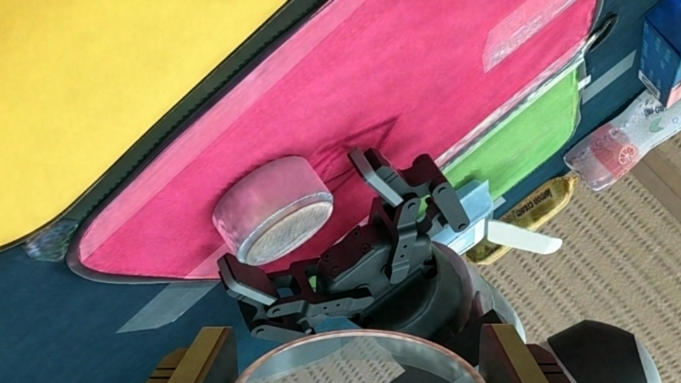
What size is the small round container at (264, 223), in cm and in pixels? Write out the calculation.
Actual span ≈ 5.6 cm
Edge pixels: (227, 243), (319, 177)
Span in the image = √((319 − 227)² + (243 − 177)²) = 113 px
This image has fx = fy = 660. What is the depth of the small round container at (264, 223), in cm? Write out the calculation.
Distance from the camera = focal length × actual span / span in the image = 660 × 5.6 / 113 = 32.7 cm
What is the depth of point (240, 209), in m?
0.313
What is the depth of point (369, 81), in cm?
31.2
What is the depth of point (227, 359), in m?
0.145
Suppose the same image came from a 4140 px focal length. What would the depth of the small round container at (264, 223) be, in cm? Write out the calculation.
Distance from the camera = focal length × actual span / span in the image = 4140 × 5.6 / 113 = 205.2 cm
